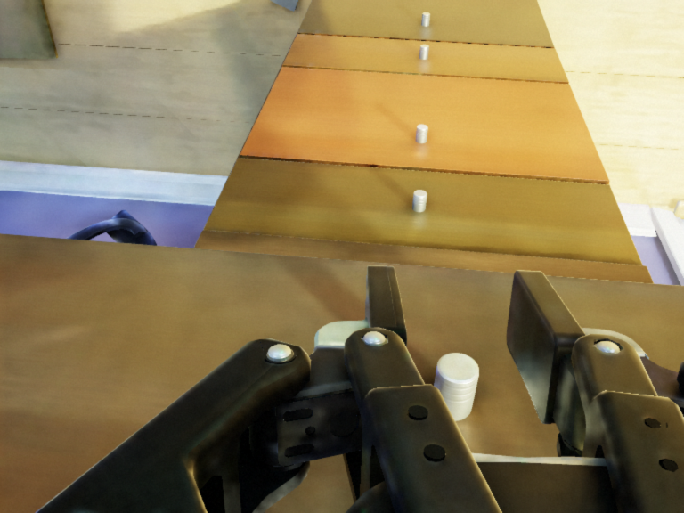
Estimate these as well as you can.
[INFO] camera-to-spot at pixel (239,62) distance (metres): 1.217
[INFO] the spot at pixel (579,305) depth (metres): 0.219
[INFO] the spot at pixel (39,20) range from camera (metres): 1.198
[INFO] line length the spot at pixel (199,419) to the spot at pixel (450,463) (metres): 0.039
[INFO] deeper of the spot at pixel (450,463) and the spot at pixel (103,79): spot at pixel (103,79)
[INFO] closer to viewer the spot at pixel (199,419) vs the spot at pixel (386,61): spot at pixel (199,419)
[INFO] the spot at pixel (239,62) to the spot at pixel (103,79) straight line (metres): 0.274
